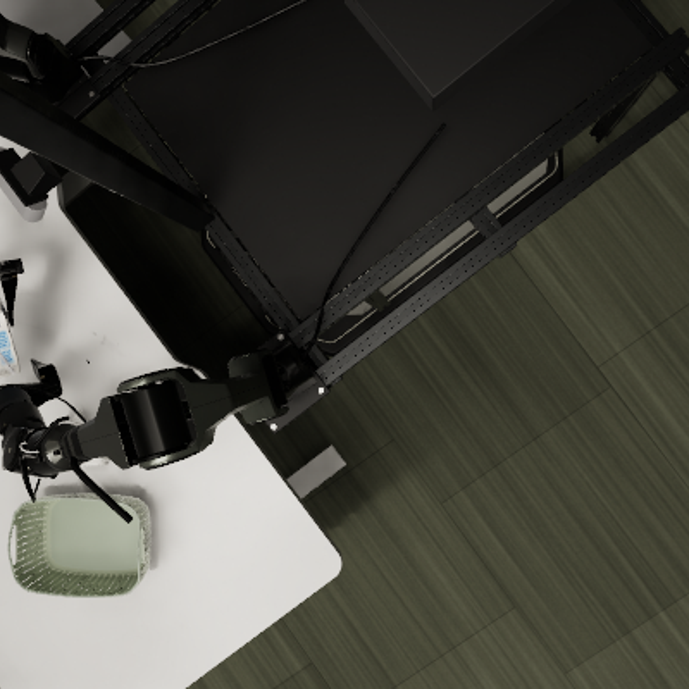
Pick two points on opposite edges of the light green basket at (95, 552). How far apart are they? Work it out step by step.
Physical size ≈ 16.2 cm
Opposite edges: (79, 492), (79, 597)
Apparent size = 597 − 492 = 105 px
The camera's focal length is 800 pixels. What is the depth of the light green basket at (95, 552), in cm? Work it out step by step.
Depth = focal length × physical size / apparent size = 800 × 16.2 / 105 = 123.4 cm
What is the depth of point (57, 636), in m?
1.320
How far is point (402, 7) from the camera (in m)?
1.172
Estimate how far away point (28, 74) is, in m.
1.162
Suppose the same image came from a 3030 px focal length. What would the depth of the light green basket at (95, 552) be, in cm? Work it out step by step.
Depth = focal length × physical size / apparent size = 3030 × 16.2 / 105 = 467.5 cm
